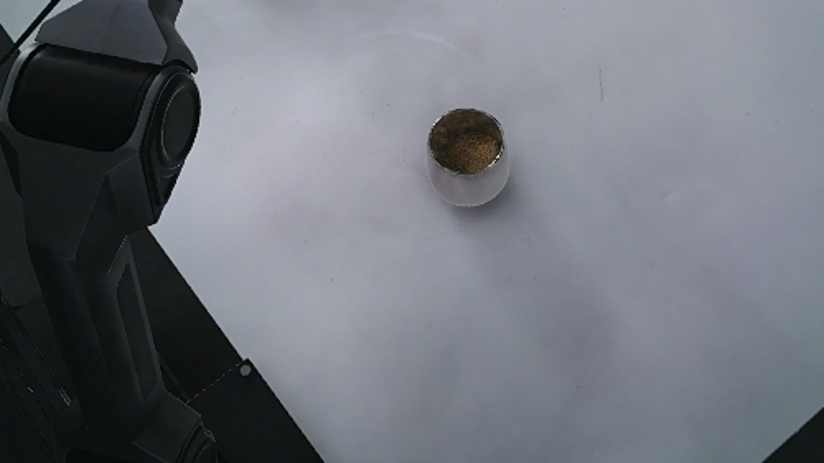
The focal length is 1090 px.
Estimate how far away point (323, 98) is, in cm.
107.2
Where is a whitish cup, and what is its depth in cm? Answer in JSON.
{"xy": [462, 193], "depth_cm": 95.9}
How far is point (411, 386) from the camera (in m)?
0.93
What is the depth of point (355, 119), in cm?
105.8
